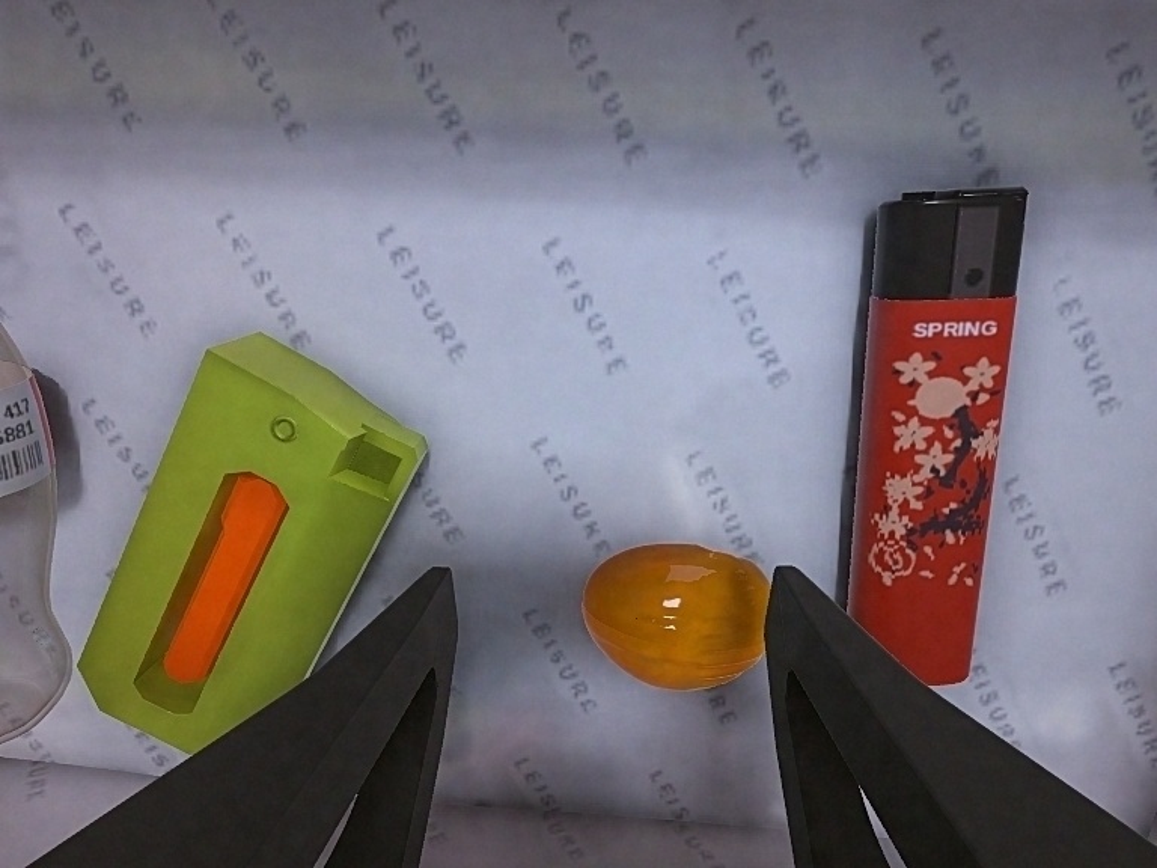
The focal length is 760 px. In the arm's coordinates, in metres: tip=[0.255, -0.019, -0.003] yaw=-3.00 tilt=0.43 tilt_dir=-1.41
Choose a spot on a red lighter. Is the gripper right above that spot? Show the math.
Red lighter: pixel (958, 252)
Spot straight below the gripper: (610, 552)
Gap right in the picture: about 0.049 m
Gap up in the picture: about 0.053 m
Picture right, in the arm's axes = (cos(yaw), sin(yaw)) = (cos(-3.00), sin(-3.00)) = (-0.990, -0.141)
Picture up, in the arm's axes = (-sin(yaw), cos(yaw)) = (0.141, -0.990)
Move = gap right * picture right + gap up * picture up = 0.049 * (-0.990, -0.141) + 0.053 * (0.141, -0.990) = (-0.041, -0.059) m
Target = tip + move = (0.255, -0.019) + (-0.041, -0.059) = (0.214, -0.078) m
Length of the move = sqrt((-0.041)^2 + (-0.059)^2) = 0.072 m
Lined up (within 0.02 m)? 0.072 >= 0.02, so no
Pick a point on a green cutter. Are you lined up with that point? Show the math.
Green cutter: pixel (308, 502)
Spot straight below the gripper: (610, 552)
Gap right in the picture: about -0.048 m
Gap up in the picture: about 0.012 m
Picture right, in the arm's axes = (cos(yaw), sin(yaw)) = (cos(-3.00), sin(-3.00)) = (-0.990, -0.141)
Picture up, in the arm's axes = (-sin(yaw), cos(yaw)) = (0.141, -0.990)
Move = gap right * picture right + gap up * picture up = -0.048 * (-0.990, -0.141) + 0.012 * (0.141, -0.990) = (0.049, -0.005) m
Target = tip + move = (0.255, -0.019) + (0.049, -0.005) = (0.304, -0.024) m
Length of the move = sqrt(0.049^2 + (-0.005)^2) = 0.049 m
Lined up (within 0.02 m)? 0.049 >= 0.02, so no
